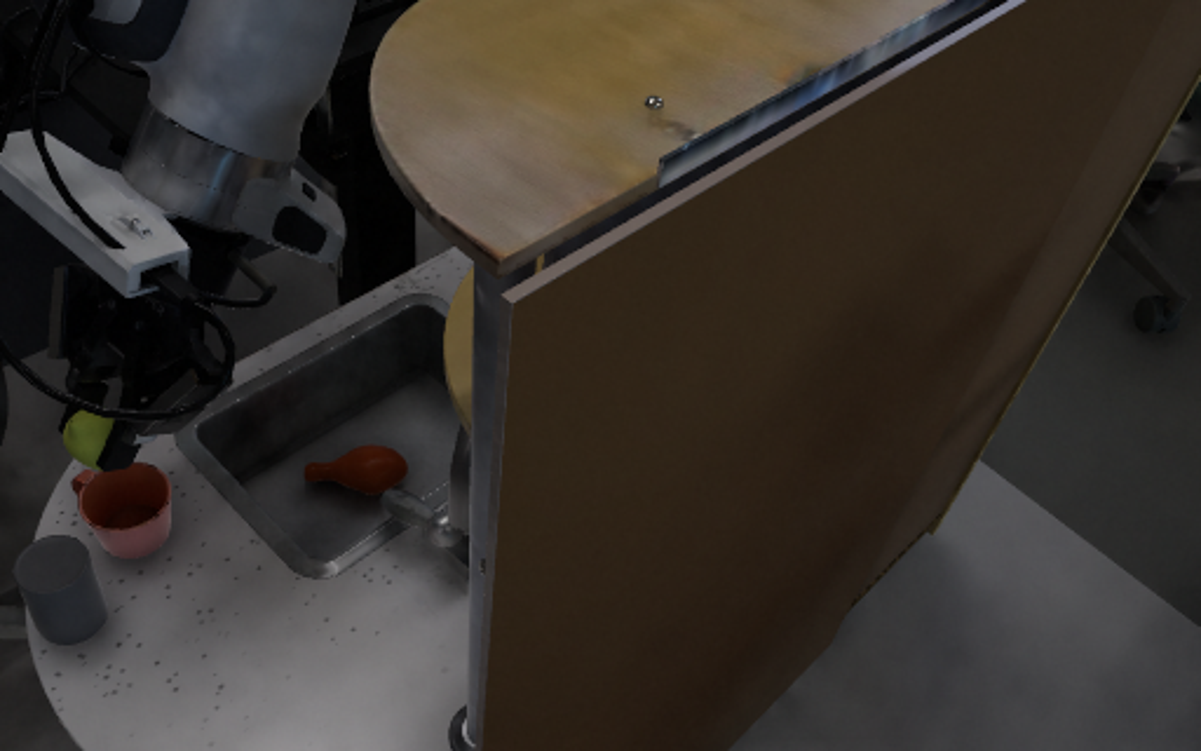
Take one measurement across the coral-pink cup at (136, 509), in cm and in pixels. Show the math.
Real span ≈ 5.9 cm
Edge pixels: (82, 518), (170, 505)
Apparent span = √((170 - 82)² + (518 - 505)²) = 89 px
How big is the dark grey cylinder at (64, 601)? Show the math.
Real span ≈ 7.3 cm
Edge pixels: (41, 537), (79, 642)
Apparent span = √((79 - 41)² + (642 - 537)²) = 112 px
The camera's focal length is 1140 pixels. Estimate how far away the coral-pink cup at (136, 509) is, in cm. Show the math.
Distance from the camera = focal length × real span / apparent span = 1140 × 5.9 / 89 = 75.6 cm
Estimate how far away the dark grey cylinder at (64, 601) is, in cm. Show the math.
Distance from the camera = focal length × real span / apparent span = 1140 × 7.3 / 112 = 74.3 cm
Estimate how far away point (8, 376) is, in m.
1.57
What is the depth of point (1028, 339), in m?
1.24
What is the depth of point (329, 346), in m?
0.92
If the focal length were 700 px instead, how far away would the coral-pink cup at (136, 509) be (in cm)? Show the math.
Distance from the camera = focal length × real span / apparent span = 700 × 5.9 / 89 = 46.4 cm
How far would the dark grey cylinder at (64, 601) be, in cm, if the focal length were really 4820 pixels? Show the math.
Distance from the camera = focal length × real span / apparent span = 4820 × 7.3 / 112 = 314.2 cm
